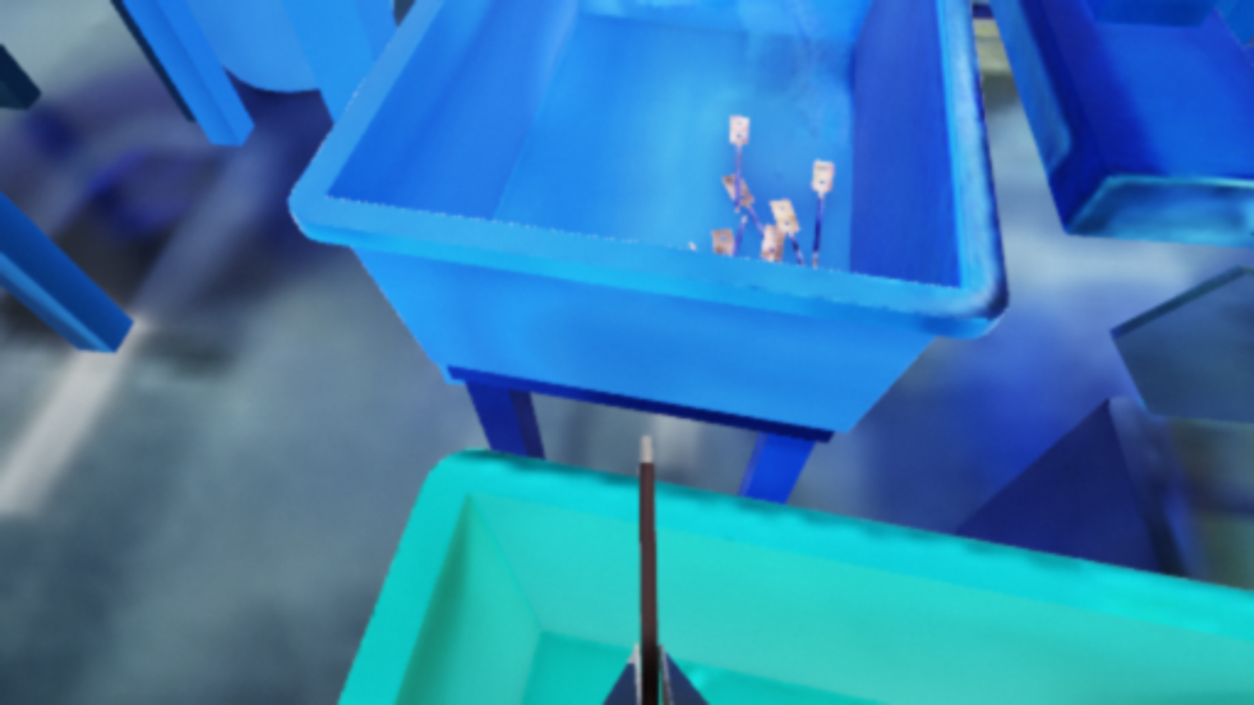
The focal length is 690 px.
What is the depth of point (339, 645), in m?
0.700
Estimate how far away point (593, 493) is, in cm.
22.0
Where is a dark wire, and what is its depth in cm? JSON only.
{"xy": [645, 463], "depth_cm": 15.8}
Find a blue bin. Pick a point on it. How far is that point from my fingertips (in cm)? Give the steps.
Where the fingertips would meet: pixel (648, 647), depth ≈ 14.3 cm
Blue bin: pixel (508, 201), depth ≈ 50.0 cm
Forward = object depth - fingertip depth = 50.0 - 14.3 = 35.7 cm
Right of the fingertips ≈ -9.0 cm
Down from the fingertips ≈ -16.9 cm
Distance = √(forward² + right² + down²) = √(35.7² + (-9.0)² + (-16.9)²) = 40.5 cm
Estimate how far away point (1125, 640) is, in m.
0.211
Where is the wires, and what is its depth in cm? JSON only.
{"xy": [770, 246], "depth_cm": 46.7}
